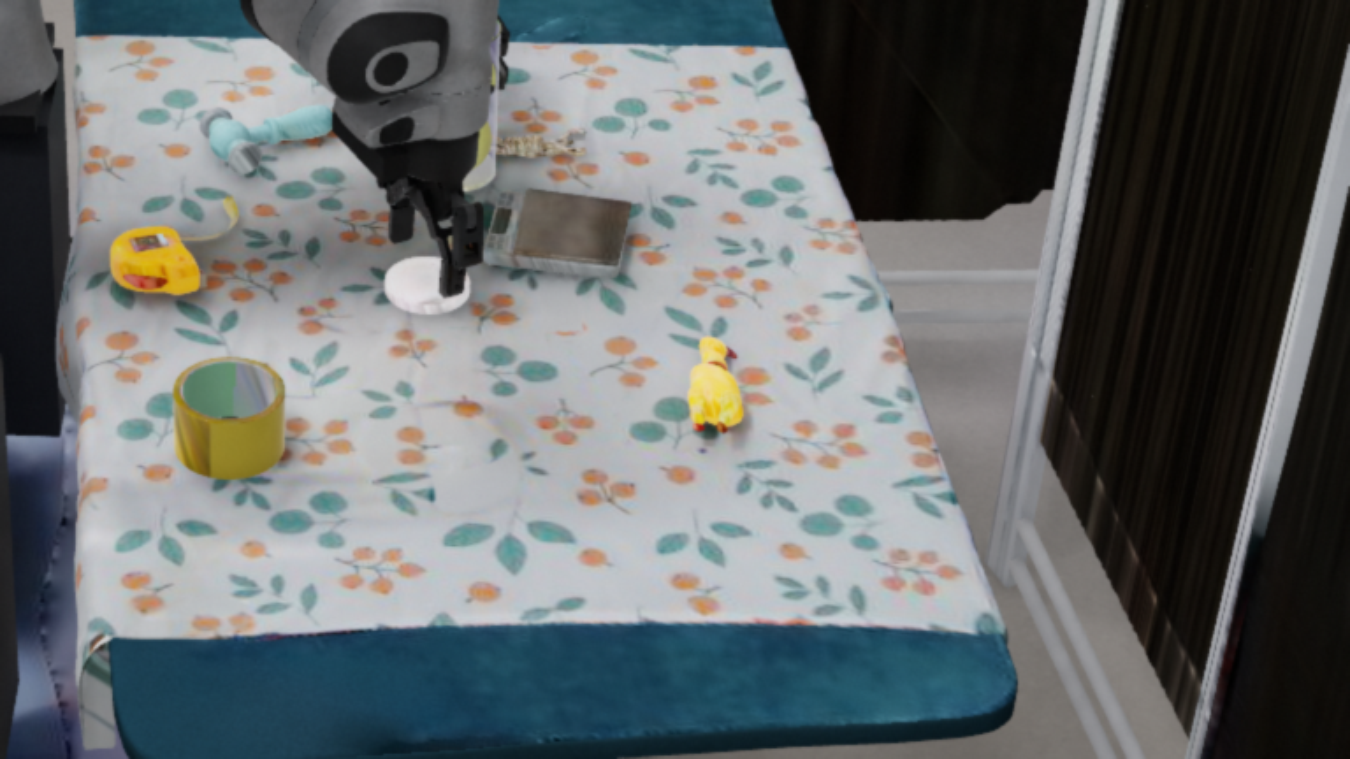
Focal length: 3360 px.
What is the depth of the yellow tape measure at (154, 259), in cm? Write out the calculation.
True span ≈ 7.7 cm
Edge pixels: (110, 255), (196, 263)
Span in pixels = √((196 - 110)² + (263 - 255)²) = 86 px
Distance from the camera = focal length × true span / span in pixels = 3360 × 7.7 / 86 = 300.8 cm
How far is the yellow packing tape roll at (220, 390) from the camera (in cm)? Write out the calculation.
True span ≈ 9.0 cm
Edge pixels: (174, 418), (284, 418)
Span in pixels = 284 - 174 = 110 px
Distance from the camera = focal length × true span / span in pixels = 3360 × 9.0 / 110 = 274.9 cm
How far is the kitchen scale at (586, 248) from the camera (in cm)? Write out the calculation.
True span ≈ 12.4 cm
Edge pixels: (490, 224), (623, 240)
Span in pixels = √((623 - 490)² + (240 - 224)²) = 134 px
Distance from the camera = focal length × true span / span in pixels = 3360 × 12.4 / 134 = 310.9 cm
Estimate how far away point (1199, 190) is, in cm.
322.8
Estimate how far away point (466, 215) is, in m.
2.882
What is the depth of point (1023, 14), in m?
3.956
